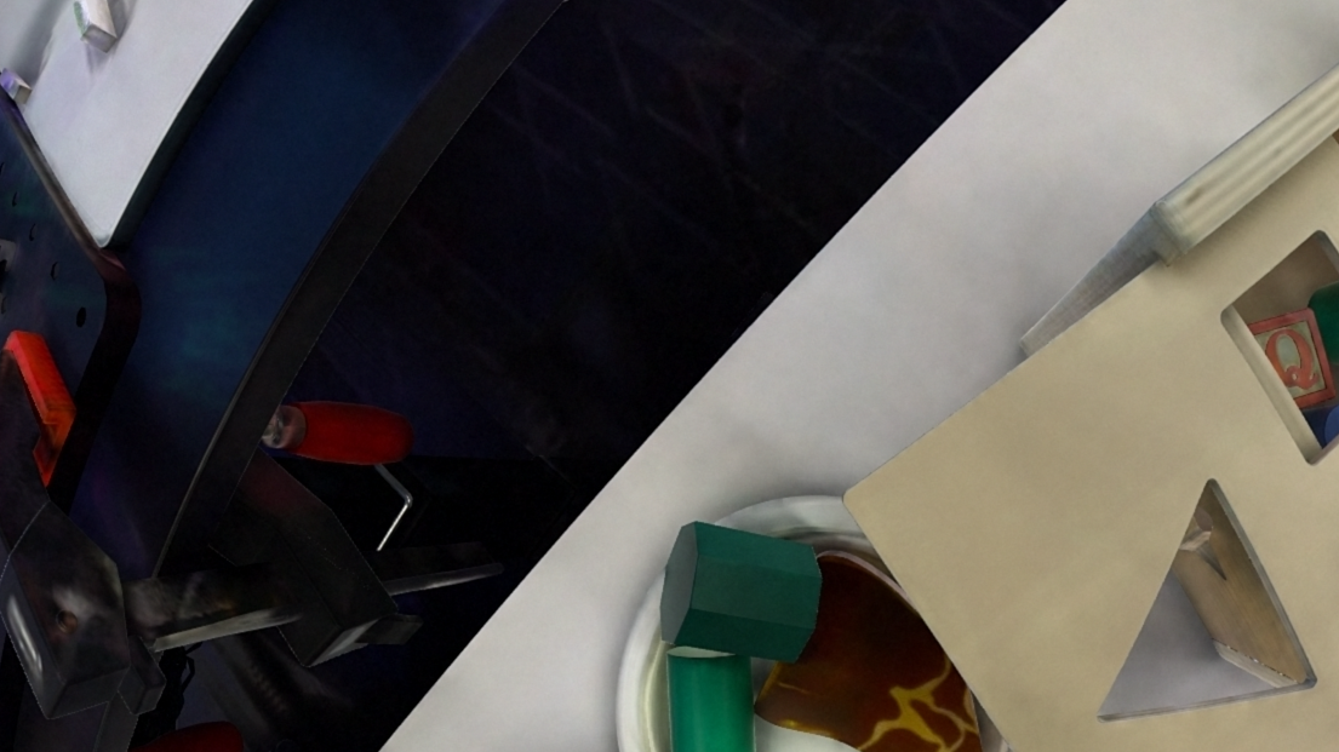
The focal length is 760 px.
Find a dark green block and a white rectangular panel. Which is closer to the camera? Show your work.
Dark green block: pixel (760, 608), depth: about 22.1 cm
White rectangular panel: pixel (93, 67), depth: about 15.7 cm
Compare the depths: 15.7 < 22.1
Closer to the camera: white rectangular panel
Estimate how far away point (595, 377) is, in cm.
107.6
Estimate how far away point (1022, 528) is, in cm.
12.7
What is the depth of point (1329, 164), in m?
0.111
